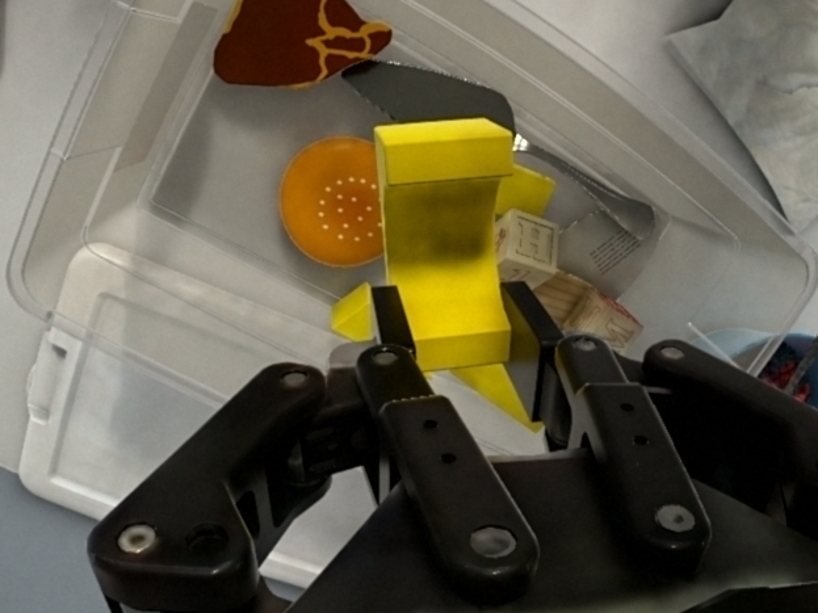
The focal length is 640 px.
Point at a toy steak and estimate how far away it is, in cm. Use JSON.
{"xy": [279, 37], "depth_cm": 30.1}
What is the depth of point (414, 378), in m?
0.117
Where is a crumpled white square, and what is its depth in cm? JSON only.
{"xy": [754, 72], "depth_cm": 31.1}
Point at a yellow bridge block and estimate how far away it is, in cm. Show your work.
Position in the image: (430, 251)
Edge pixels: (442, 120), (463, 367)
Span in the image = sqrt((463 - 442)^2 + (367 - 120)^2) = 248 px
Actual span ≈ 6.2 cm
Distance from the camera = focal length * actual span / span in the image = 640 * 6.2 / 248 = 16.0 cm
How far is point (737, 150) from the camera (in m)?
0.335
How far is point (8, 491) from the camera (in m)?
0.409
